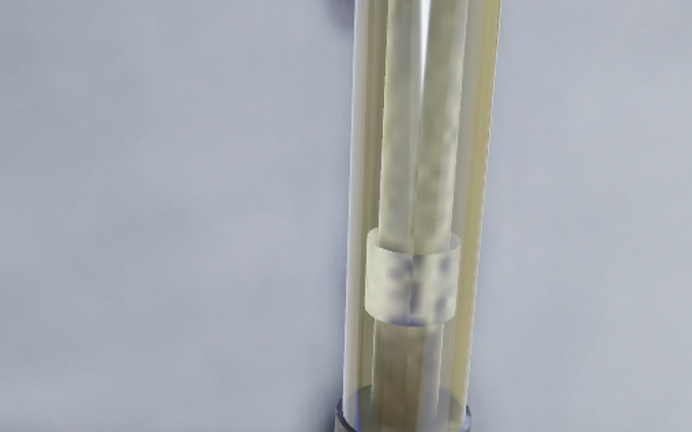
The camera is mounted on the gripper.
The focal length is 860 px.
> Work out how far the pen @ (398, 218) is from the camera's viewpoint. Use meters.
0.057 metres
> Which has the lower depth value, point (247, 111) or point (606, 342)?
Point (247, 111)
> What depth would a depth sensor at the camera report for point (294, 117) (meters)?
0.063 metres
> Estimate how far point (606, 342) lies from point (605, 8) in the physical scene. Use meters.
0.032 metres
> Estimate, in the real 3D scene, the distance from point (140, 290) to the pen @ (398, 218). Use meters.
0.019 metres
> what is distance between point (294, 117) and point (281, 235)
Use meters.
0.009 metres
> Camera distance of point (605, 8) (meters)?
0.071 metres
